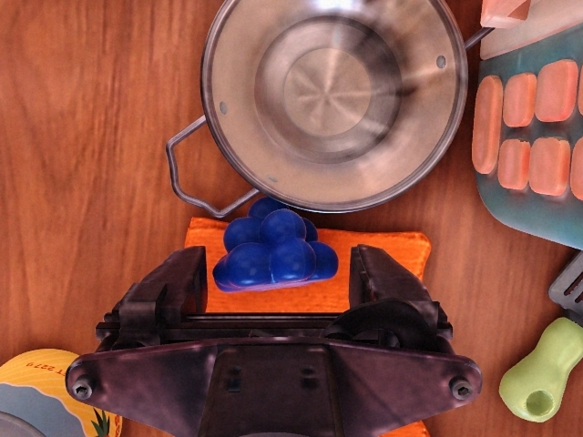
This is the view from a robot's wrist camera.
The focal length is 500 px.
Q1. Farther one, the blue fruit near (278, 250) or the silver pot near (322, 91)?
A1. silver pot

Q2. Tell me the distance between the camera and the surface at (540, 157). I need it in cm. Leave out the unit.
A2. 15.2

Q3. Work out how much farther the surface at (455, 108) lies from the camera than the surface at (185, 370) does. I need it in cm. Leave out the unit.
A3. 6.4

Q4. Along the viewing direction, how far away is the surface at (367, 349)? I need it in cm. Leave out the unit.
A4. 12.0

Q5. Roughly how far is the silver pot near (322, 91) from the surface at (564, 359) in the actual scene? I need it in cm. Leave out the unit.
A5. 15.2

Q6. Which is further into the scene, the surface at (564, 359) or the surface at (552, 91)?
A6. surface at (564, 359)

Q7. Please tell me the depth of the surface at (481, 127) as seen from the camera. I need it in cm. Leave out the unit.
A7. 19.6

